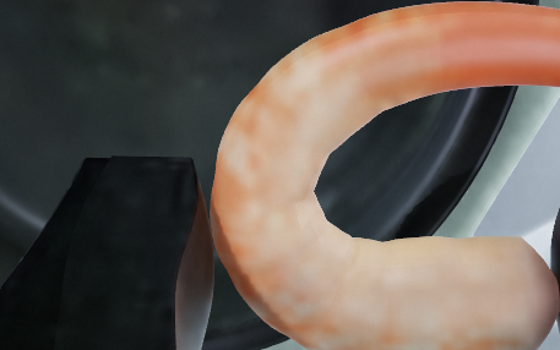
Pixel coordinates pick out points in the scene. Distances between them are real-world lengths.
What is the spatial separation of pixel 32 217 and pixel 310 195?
0.407ft

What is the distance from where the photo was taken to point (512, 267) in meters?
0.078

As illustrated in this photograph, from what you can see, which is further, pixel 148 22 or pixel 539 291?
pixel 148 22

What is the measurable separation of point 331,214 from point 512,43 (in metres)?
0.100

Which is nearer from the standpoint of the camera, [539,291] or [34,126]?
[539,291]

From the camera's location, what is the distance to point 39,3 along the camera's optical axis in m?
0.171

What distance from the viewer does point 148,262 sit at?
6.9cm

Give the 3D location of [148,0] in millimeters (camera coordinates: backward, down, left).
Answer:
(-166, -39, 29)

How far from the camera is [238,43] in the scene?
0.539 ft

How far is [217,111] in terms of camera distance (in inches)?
6.67

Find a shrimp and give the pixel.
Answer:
(289,120)

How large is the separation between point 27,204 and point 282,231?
0.408 ft

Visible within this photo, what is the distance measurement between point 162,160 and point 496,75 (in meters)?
0.037

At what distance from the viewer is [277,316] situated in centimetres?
8.3

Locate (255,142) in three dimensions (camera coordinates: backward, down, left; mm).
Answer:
(-78, -3, 3)

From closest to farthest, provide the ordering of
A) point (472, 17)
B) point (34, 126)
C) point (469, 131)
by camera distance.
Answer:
1. point (472, 17)
2. point (469, 131)
3. point (34, 126)

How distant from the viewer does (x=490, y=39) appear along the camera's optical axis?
71 millimetres

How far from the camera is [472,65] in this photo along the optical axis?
0.237 ft
